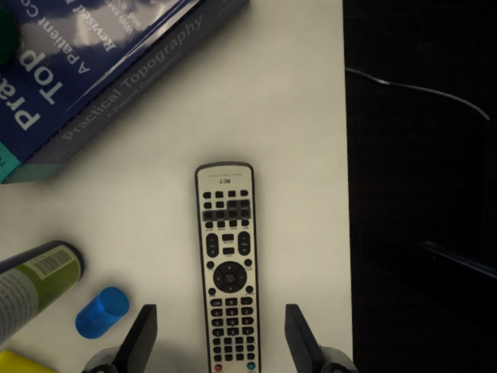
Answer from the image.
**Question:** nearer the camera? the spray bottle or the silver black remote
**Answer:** The spray bottle.

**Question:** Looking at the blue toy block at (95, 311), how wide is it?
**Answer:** roughly 0.030 m

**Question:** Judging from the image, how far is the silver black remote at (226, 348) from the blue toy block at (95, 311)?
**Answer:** Looks like 0.121 m.

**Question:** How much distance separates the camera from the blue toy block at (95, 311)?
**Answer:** The camera is 0.175 m from the blue toy block at (95, 311).

